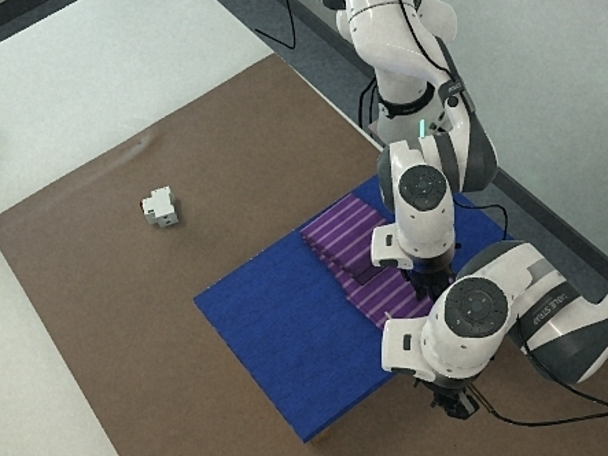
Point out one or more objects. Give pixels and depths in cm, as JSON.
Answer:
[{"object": "white circuit breaker", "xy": [154, 210], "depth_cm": 192.4}, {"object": "board", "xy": [341, 349], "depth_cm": 159.2}]

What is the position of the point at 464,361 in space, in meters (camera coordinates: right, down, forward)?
(0.183, 0.153, 1.036)

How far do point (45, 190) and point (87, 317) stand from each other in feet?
1.26

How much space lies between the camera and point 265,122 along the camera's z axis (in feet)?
6.83

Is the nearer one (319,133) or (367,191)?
(367,191)

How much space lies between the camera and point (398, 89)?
6.449 feet

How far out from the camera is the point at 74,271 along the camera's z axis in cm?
190.9

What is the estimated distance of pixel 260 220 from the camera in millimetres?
1914

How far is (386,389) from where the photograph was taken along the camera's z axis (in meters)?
1.64

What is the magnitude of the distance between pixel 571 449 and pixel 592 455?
0.03 m

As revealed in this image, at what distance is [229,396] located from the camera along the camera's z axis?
1.68m

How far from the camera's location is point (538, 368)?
1050 millimetres

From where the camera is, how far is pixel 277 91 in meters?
2.14

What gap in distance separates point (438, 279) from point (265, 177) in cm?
64.5

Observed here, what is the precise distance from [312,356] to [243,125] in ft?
2.28

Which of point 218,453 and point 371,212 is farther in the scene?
point 371,212

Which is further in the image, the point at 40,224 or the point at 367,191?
the point at 40,224

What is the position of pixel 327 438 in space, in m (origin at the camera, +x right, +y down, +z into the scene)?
(0.041, 0.372, 1.604)
